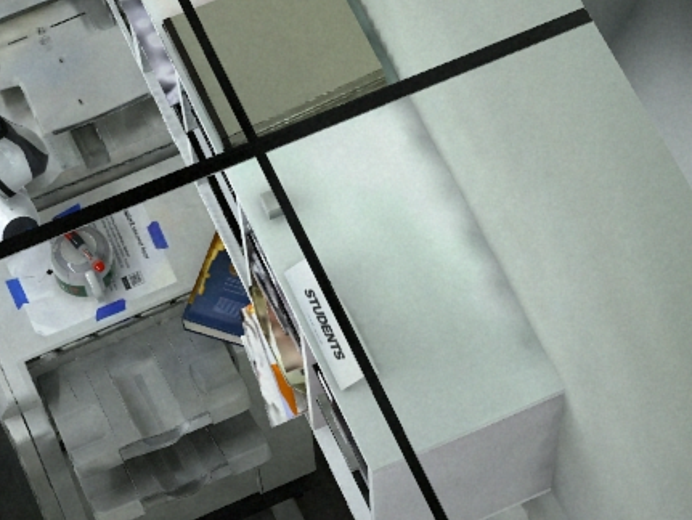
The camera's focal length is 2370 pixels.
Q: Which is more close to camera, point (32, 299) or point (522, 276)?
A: Point (522, 276)
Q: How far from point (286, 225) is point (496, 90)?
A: 0.55 m
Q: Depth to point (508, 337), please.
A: 3.49 m
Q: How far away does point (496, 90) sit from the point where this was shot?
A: 3.15 m
